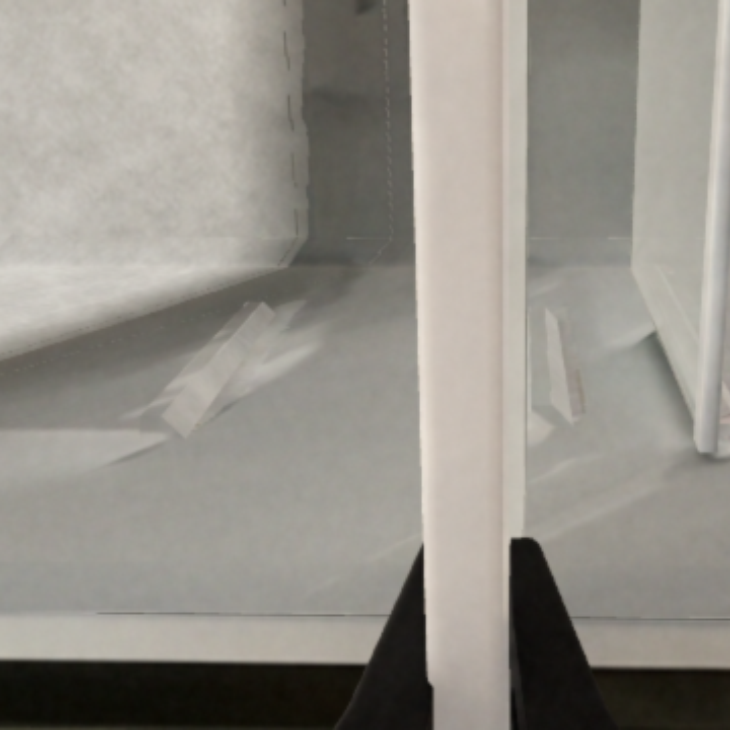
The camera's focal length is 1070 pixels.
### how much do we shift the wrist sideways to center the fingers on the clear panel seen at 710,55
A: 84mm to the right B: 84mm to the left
A: 84mm to the right

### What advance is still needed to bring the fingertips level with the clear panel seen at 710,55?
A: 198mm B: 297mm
B: 297mm

